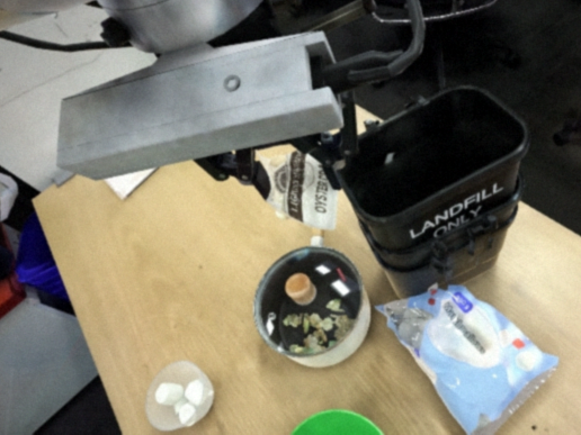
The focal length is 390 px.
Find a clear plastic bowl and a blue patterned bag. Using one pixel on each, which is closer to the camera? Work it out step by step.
Clear plastic bowl: at (162, 414), depth ≈ 57.8 cm
Blue patterned bag: at (485, 377), depth ≈ 47.7 cm
Compare the depths: 47.7 < 57.8
Answer: blue patterned bag
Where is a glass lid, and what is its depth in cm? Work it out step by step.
Location: (304, 317)
Edges: (267, 343), (351, 259)
Span in pixels = √((351 − 267)² + (343 − 259)²) = 119 px
Real span ≈ 16.8 cm
Depth = focal length × real span / span in pixels = 390 × 16.8 / 119 = 55.1 cm
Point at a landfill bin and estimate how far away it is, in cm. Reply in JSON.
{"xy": [459, 173], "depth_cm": 55.3}
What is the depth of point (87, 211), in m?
0.920
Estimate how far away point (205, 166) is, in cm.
31.0
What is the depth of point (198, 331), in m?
0.678
